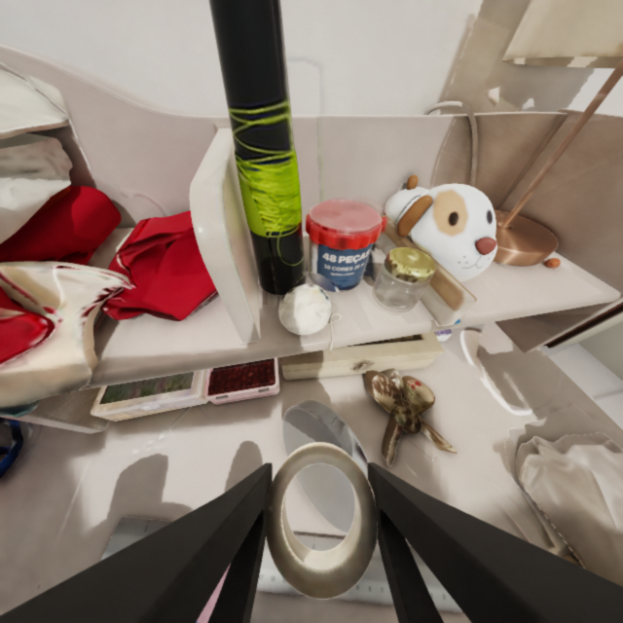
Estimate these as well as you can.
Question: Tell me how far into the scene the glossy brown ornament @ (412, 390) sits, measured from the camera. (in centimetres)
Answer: 25.9

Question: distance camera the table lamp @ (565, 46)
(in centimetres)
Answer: 13.2

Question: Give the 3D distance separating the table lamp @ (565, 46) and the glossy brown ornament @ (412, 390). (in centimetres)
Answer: 30.9

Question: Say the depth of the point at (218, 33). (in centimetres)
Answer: 8.9

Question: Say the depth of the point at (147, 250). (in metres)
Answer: 0.178

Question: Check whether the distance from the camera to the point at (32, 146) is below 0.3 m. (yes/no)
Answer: Yes

